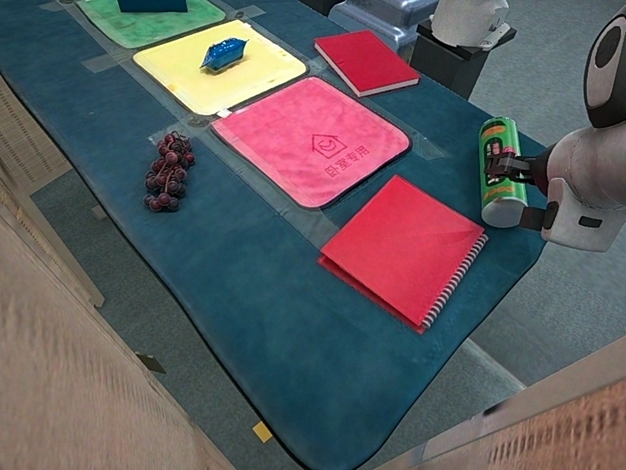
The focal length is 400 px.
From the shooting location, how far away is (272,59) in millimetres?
895

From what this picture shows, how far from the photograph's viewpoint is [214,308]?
1.754 feet

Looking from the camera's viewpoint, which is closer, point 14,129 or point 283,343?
point 283,343

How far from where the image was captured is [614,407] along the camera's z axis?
220mm

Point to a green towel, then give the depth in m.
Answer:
[163, 20], 0.959 m

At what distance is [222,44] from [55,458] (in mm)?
823

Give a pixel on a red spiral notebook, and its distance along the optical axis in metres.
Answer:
(371, 252), 0.585 metres

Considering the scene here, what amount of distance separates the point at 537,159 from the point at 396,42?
30.52 inches

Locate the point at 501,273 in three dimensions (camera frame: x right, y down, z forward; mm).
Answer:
(286, 59, 603)

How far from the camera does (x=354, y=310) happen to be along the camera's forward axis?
548mm

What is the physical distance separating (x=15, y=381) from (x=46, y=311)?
0.134 ft

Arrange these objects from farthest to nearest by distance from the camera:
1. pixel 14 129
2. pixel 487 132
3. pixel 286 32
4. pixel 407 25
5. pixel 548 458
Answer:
pixel 14 129
pixel 407 25
pixel 286 32
pixel 487 132
pixel 548 458

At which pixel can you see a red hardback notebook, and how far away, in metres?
(367, 65), 0.884 metres

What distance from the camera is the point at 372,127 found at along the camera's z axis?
779 mm

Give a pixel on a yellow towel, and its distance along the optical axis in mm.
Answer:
[269,55], 904 mm

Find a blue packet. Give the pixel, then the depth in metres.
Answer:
(218,55), 0.818 metres

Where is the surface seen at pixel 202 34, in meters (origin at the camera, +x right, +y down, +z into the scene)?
(-0.260, -0.471, 0.936)

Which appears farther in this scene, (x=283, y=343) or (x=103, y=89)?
(x=103, y=89)

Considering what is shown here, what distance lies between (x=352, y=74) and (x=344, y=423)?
2.272 feet

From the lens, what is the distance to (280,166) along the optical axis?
0.696 metres

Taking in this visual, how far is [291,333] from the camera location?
1.711 feet

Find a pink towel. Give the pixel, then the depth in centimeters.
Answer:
[267, 117], 77.4 centimeters

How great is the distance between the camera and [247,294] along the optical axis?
550 millimetres
